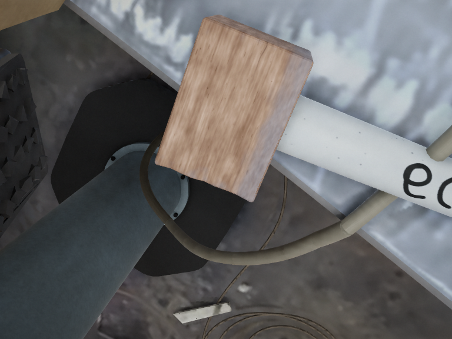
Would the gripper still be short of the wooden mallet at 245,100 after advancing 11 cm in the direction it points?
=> yep
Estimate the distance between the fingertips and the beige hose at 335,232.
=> It measures 25.2 cm.
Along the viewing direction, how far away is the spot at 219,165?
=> The spot at 219,165 sits about 28.1 cm away.
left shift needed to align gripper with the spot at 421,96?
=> nope
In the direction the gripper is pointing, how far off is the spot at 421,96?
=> Close to 20.1 cm.
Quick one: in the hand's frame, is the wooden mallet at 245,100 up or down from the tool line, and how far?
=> Move 6.3 cm down.
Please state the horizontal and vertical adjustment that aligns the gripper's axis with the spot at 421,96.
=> Shift 10.5 cm right and 7.2 cm down.
